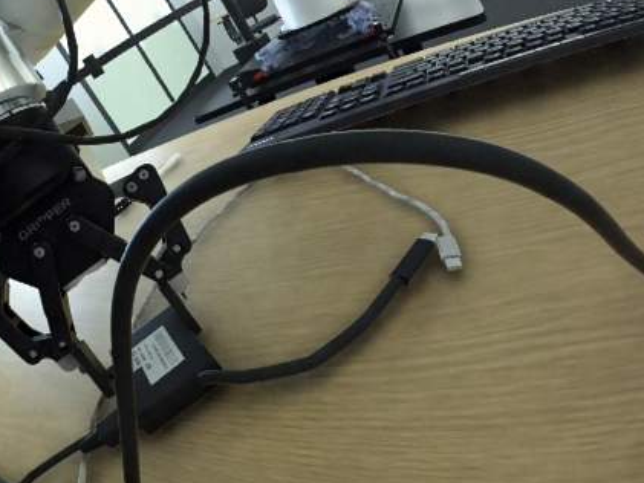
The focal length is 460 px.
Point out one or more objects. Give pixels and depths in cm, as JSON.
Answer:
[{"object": "black keyboard", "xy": [563, 38], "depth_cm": 30.5}]

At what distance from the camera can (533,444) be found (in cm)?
14.5

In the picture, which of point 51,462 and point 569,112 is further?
point 569,112

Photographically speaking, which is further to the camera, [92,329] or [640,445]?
[92,329]

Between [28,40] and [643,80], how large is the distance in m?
0.455

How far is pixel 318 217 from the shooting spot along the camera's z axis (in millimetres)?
329

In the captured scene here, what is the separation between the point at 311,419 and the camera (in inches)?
7.72

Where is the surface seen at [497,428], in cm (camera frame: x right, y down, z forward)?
(6.9, 7.0, 15.7)

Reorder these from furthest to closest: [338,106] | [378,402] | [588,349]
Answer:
1. [338,106]
2. [378,402]
3. [588,349]

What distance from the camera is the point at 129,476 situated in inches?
4.90

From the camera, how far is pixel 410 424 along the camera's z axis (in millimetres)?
175

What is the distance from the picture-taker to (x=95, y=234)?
0.753 ft

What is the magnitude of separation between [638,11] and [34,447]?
56.9 centimetres

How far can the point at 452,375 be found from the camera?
18.5cm

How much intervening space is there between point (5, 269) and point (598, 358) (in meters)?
0.296

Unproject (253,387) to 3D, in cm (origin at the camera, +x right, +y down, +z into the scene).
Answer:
(-3.3, 7.5, 22.5)

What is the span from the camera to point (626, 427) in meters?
0.132

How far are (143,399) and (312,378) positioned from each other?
0.307ft
